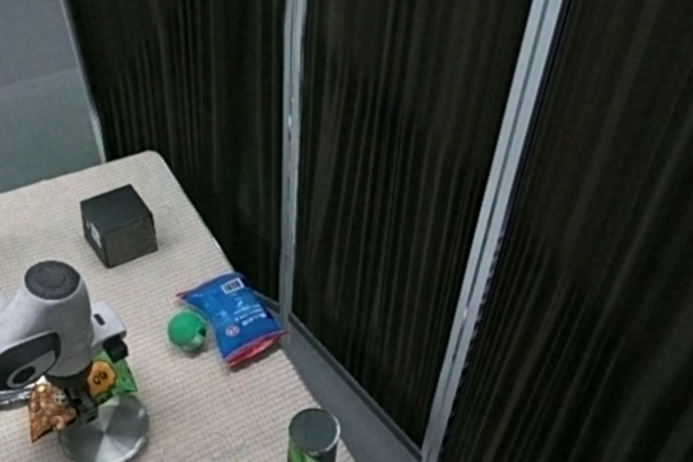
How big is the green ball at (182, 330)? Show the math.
Physical size ≈ 6.7 cm
Edges: (167, 330), (206, 330)
Size in the image = 206 - 167 = 39 px
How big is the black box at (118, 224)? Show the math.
Physical size ≈ 13.8 cm
Edges: (106, 191), (131, 260)
Size in the image = √((131 - 106)² + (260 - 191)²) = 73 px
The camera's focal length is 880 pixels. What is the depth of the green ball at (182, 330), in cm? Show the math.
Distance from the camera = focal length × physical size / size in the image = 880 × 6.7 / 39 = 151.2 cm
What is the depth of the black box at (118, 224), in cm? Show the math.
Distance from the camera = focal length × physical size / size in the image = 880 × 13.8 / 73 = 166.4 cm
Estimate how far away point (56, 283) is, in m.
1.112
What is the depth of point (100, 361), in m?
1.394
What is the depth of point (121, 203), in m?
1.630
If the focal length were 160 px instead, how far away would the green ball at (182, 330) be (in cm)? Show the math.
Distance from the camera = focal length × physical size / size in the image = 160 × 6.7 / 39 = 27.5 cm
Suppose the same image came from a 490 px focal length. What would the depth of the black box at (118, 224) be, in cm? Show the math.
Distance from the camera = focal length × physical size / size in the image = 490 × 13.8 / 73 = 92.6 cm
